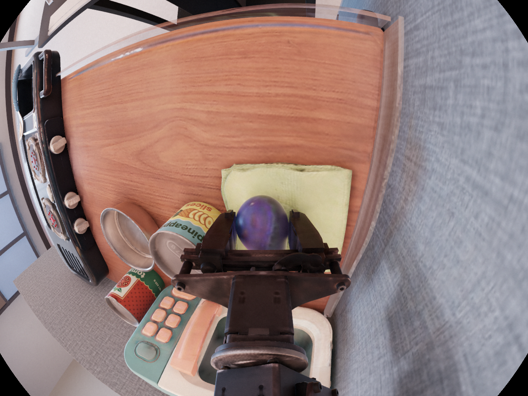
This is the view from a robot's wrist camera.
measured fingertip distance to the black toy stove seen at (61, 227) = 35.2cm
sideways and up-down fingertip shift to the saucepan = left 19.8cm, then down 8.0cm
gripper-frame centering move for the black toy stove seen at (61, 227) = left 34.3cm, then down 5.9cm
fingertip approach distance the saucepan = 6.9cm
